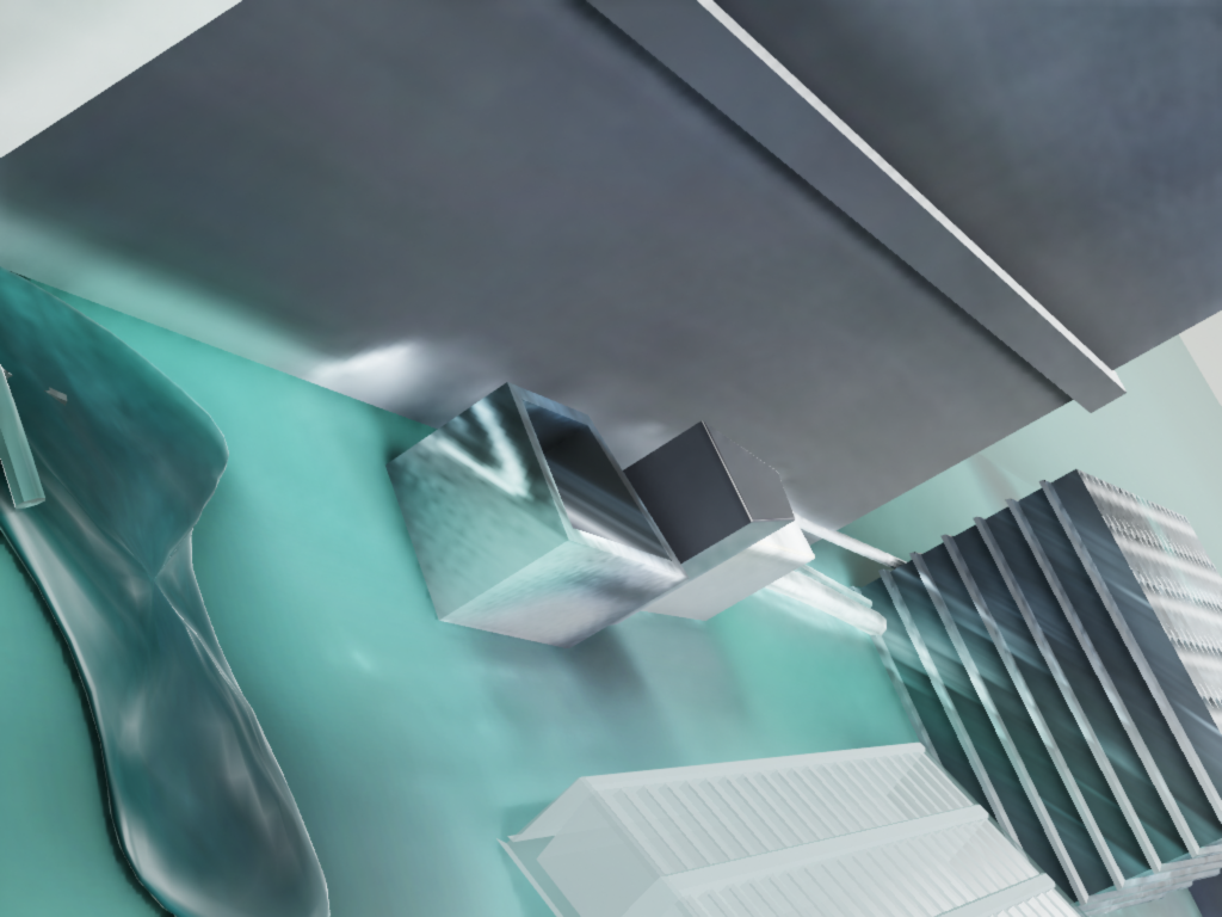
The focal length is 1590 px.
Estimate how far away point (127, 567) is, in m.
0.37
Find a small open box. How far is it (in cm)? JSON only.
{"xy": [518, 523], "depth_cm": 47.7}
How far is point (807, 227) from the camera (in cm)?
51.2
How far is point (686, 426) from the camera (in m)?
0.61
